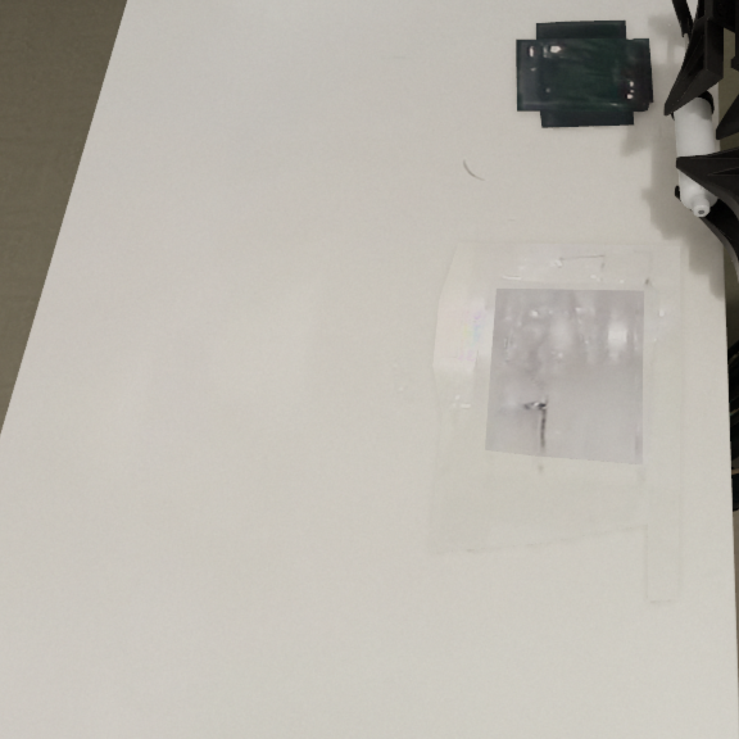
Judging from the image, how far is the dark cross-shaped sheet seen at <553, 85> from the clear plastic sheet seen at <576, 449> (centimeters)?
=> 43.2
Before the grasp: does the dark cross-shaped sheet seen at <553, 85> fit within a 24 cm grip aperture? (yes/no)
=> Yes.
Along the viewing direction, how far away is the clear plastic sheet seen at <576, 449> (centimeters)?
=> 93.5
